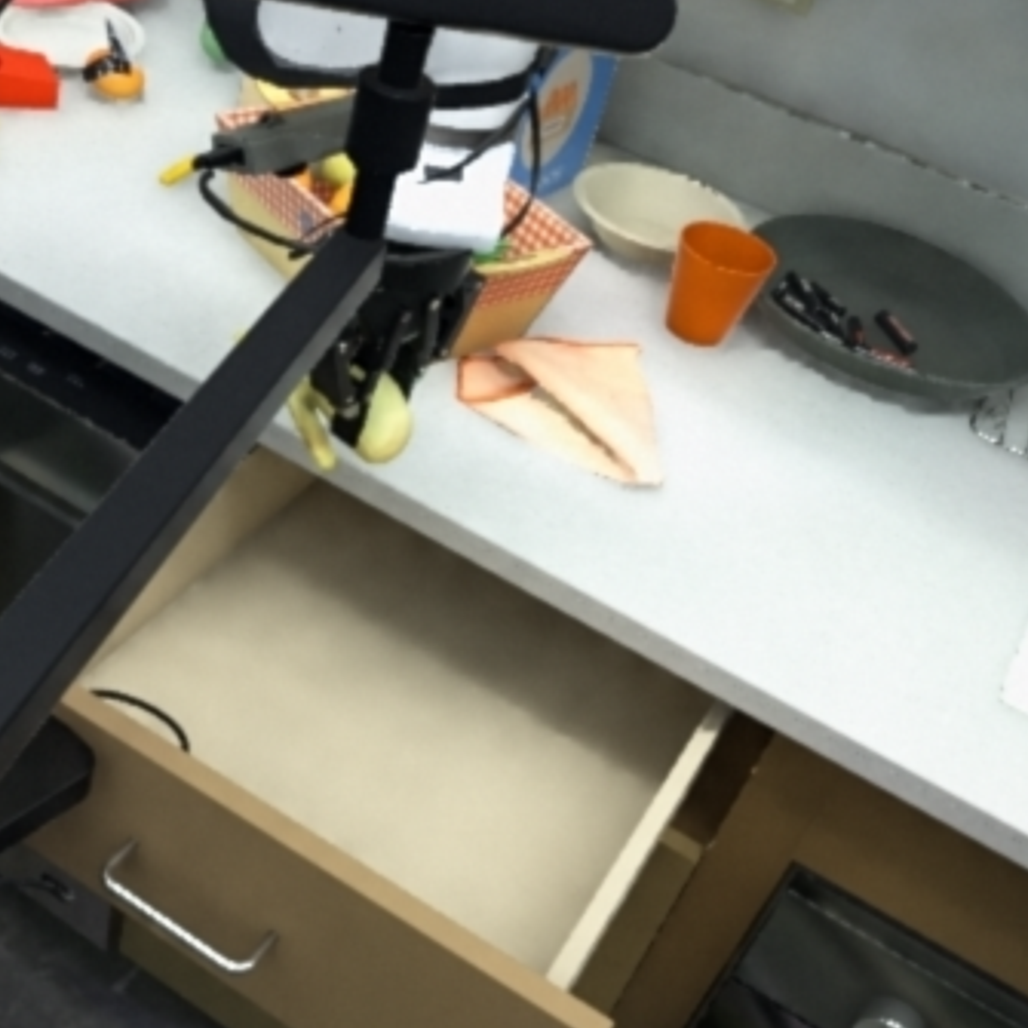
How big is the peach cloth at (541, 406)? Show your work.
Real size: about 14.9 cm
Opposite edges: (457, 400), (653, 416)
Size in pixels = sqrt((653 - 457)^2 + (416 - 400)^2) = 197 px
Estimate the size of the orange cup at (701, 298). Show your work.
Real size: about 10.4 cm
Opposite edges: (681, 340), (737, 227)
Size in pixels = sqrt((737 - 681)^2 + (340 - 227)^2) = 126 px
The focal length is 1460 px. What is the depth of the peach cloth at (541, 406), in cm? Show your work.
Depth = focal length * real size / size in pixels = 1460 * 14.9 / 197 = 110.4 cm
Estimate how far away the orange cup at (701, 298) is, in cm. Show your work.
Depth = focal length * real size / size in pixels = 1460 * 10.4 / 126 = 120.5 cm
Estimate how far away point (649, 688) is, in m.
1.134
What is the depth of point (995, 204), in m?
1.305
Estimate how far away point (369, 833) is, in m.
0.983
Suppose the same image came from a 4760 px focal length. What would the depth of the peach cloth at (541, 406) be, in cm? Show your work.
Depth = focal length * real size / size in pixels = 4760 * 14.9 / 197 = 360.0 cm
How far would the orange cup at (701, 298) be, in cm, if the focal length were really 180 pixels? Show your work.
Depth = focal length * real size / size in pixels = 180 * 10.4 / 126 = 14.9 cm
